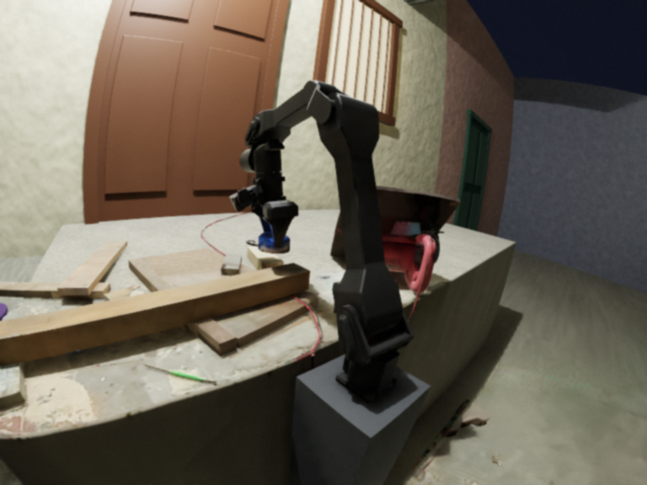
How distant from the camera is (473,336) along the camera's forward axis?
138.3cm

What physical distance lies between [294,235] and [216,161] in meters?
0.60

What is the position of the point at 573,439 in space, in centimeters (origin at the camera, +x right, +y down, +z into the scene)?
(130.2, 102.5, 81.9)

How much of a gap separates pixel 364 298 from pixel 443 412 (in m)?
1.28

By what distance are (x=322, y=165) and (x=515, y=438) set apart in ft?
6.46

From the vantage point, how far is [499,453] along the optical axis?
86.3 cm

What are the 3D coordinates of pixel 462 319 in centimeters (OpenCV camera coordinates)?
(58.7, 32.4, 107.7)

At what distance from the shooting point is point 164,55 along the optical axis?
3.267ft

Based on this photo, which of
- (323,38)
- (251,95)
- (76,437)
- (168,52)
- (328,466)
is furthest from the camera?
(323,38)

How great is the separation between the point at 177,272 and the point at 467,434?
1.37 metres

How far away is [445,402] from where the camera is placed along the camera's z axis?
4.080 ft

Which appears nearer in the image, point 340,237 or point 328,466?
point 328,466

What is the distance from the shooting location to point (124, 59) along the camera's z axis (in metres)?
0.88

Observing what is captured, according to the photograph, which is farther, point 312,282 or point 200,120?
point 200,120

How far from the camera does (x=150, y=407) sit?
259 mm

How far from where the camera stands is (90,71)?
0.81 m

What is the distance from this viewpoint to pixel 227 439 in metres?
0.35
